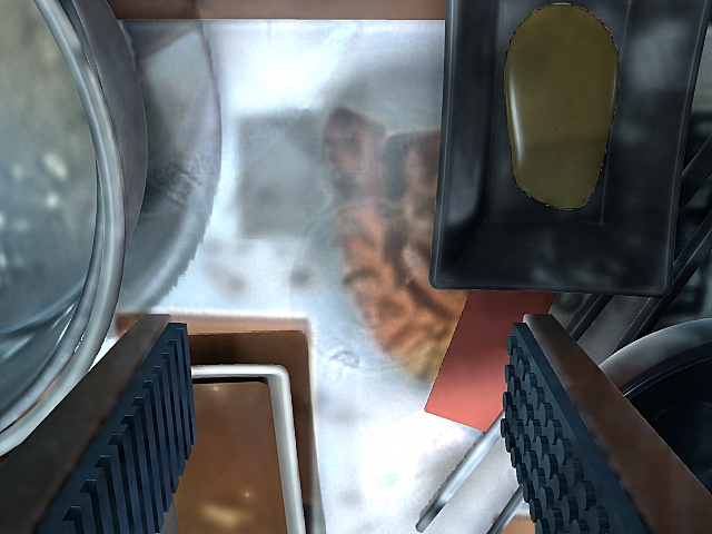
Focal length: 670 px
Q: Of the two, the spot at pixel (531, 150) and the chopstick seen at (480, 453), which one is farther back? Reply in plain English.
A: It would be the chopstick seen at (480, 453).
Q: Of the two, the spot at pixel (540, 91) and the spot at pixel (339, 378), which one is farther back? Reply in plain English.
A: It would be the spot at pixel (339, 378).
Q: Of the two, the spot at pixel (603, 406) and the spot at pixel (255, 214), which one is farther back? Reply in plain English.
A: It would be the spot at pixel (255, 214).
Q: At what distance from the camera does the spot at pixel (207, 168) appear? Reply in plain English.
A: It's about 212 mm away.
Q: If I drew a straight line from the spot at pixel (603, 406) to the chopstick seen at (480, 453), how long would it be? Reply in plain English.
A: Looks like 154 mm.
